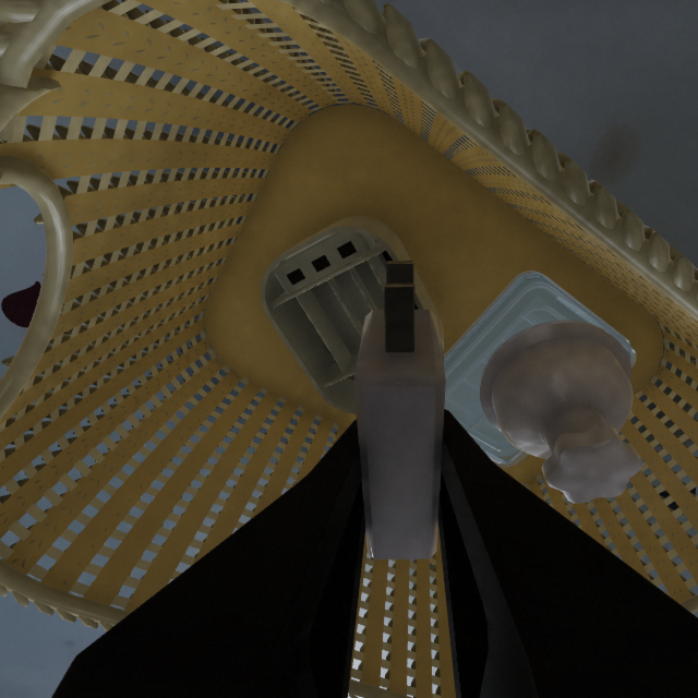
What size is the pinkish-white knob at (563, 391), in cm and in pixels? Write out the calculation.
Real span: about 5.3 cm
Endpoints: (512, 336), (637, 471)
Span in pixels = sqrt((637 - 512)^2 + (471 - 336)^2) = 184 px
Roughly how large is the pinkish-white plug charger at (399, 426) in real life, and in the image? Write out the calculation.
Real span: about 7.3 cm
Endpoints: (399, 260), (399, 559)
Span in pixels = 559 - 260 = 299 px
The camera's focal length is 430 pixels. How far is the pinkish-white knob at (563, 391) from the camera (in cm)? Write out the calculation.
Distance from the camera = focal length * real span / span in pixels = 430 * 5.3 / 184 = 12.4 cm
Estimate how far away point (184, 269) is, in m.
0.127
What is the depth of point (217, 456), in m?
0.150
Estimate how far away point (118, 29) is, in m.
0.054
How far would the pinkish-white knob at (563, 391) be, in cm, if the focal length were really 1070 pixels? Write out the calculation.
Distance from the camera = focal length * real span / span in pixels = 1070 * 5.3 / 184 = 30.8 cm
